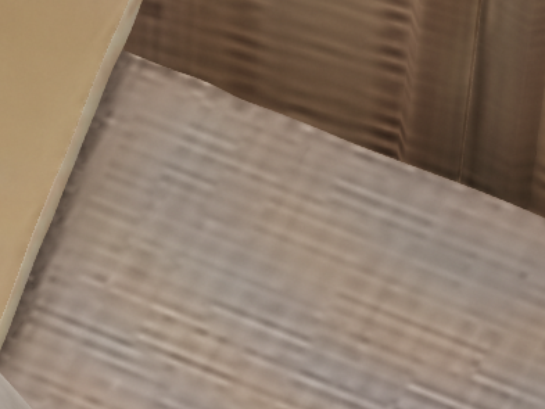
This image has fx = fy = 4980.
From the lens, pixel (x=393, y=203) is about 1.93 meters away.
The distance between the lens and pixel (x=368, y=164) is 1.95 meters.
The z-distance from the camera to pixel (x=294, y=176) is 1.94 meters.
